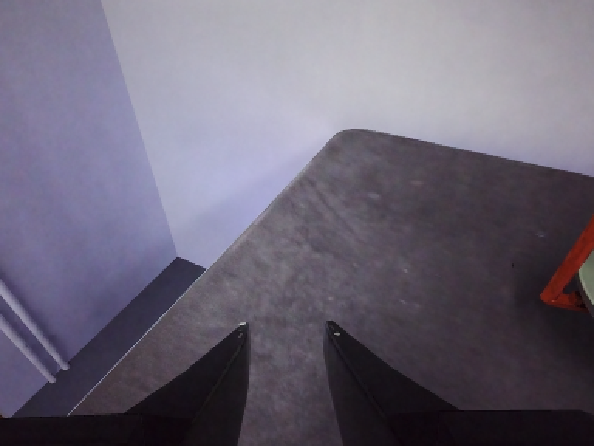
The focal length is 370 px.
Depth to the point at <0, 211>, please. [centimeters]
Somewhere near 84.7 centimeters.
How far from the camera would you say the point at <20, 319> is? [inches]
The point at <20, 319> sits about 38.4 inches away.
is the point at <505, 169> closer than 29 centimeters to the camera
no
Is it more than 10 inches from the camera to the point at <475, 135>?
yes
